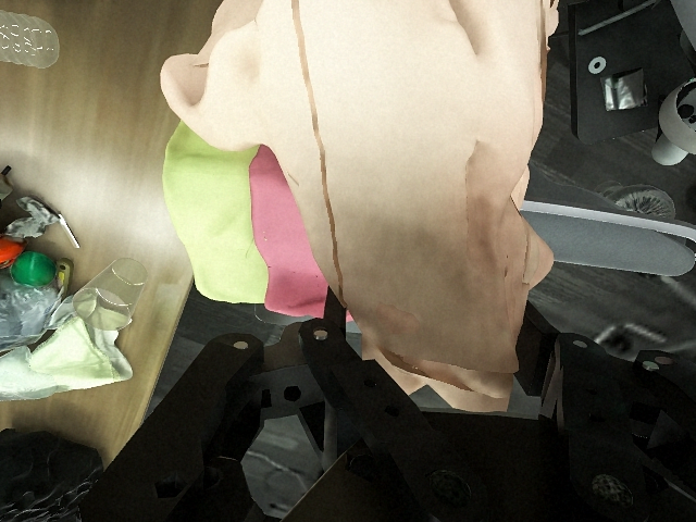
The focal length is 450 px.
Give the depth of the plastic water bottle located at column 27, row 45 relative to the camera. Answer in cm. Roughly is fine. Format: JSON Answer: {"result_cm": 53}
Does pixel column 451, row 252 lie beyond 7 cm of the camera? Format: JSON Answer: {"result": true}
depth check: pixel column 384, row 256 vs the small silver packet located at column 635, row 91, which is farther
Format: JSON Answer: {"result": "small silver packet located at column 635, row 91"}
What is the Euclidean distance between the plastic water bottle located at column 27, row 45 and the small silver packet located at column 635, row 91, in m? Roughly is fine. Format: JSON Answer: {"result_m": 0.74}
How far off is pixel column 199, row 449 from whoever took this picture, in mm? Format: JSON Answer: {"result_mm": 82}
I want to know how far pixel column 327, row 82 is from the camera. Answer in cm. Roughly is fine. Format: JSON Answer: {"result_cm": 12}
